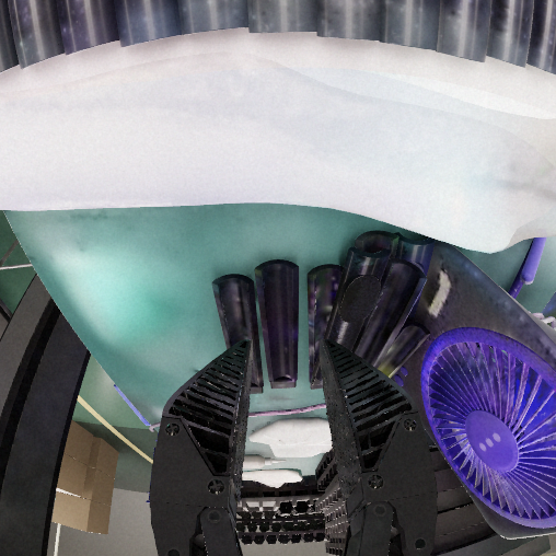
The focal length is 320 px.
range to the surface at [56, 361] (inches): 16
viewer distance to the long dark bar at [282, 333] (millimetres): 203
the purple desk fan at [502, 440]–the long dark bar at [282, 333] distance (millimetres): 149
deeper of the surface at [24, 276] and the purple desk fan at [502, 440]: surface at [24, 276]
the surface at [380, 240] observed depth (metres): 0.15
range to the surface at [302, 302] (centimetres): 19
